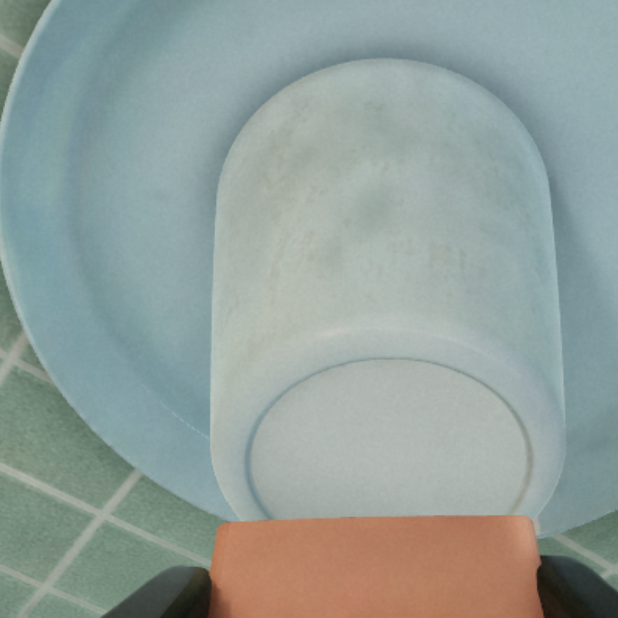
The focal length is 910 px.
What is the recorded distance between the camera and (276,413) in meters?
0.138

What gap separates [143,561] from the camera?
29.0 cm

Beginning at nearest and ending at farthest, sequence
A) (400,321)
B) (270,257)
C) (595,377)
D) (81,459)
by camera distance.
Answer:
(400,321) → (270,257) → (595,377) → (81,459)

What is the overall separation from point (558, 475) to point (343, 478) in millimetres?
34

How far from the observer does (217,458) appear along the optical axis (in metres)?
0.144

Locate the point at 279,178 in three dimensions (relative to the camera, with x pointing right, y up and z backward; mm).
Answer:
(-5, 23, -166)

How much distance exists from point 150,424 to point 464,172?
0.118 meters

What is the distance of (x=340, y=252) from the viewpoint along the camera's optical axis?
14.1 cm

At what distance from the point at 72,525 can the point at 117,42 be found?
155mm

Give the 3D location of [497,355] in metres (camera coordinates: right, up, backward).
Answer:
(0.027, -0.007, -0.130)

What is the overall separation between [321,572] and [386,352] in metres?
0.042

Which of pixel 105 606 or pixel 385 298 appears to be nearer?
pixel 385 298

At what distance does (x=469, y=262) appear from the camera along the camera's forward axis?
0.461ft

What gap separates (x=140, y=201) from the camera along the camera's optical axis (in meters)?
0.212

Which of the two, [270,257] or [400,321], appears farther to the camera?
[270,257]

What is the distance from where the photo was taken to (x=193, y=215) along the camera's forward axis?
214mm

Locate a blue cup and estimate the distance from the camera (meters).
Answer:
[366,212], 0.147 meters

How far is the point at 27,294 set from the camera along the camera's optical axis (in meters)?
0.212
